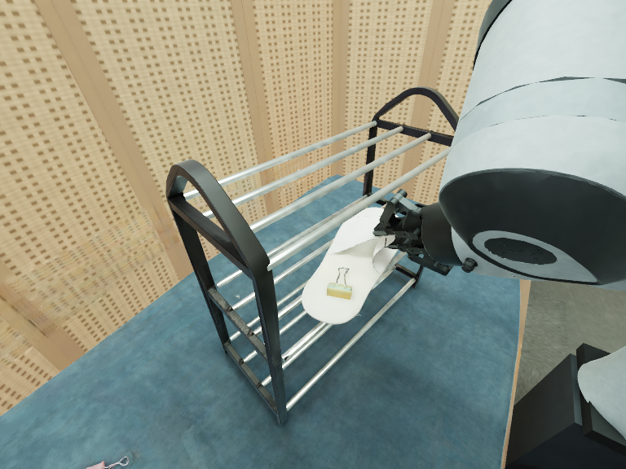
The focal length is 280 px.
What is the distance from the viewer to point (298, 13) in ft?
3.030

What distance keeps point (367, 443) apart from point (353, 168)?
3.747ft

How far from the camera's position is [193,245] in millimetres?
384

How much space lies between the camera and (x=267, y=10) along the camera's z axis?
0.863 metres

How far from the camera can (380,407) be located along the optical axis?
1.584 ft

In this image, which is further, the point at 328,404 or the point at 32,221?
the point at 32,221

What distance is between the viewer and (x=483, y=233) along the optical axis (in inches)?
5.90

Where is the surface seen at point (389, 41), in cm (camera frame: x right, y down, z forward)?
(28.2, -71.2, 102.7)

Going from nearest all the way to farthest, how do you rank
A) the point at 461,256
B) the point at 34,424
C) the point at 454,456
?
the point at 461,256, the point at 454,456, the point at 34,424

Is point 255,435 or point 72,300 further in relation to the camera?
point 72,300

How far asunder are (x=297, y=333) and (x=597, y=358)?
0.564 metres

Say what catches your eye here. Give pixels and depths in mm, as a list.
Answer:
- yellow binder clip [332, 291]: 379 mm
- white slipper [350, 244]: 447 mm
- shoe rack [253, 253]: 235 mm

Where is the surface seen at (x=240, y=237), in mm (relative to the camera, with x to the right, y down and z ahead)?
(-60, 2, 232)

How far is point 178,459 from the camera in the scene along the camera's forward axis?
435mm

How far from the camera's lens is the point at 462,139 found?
0.154 metres

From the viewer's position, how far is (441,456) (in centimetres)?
42.8

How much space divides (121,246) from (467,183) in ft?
3.214

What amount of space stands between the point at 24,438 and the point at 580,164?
0.778 m
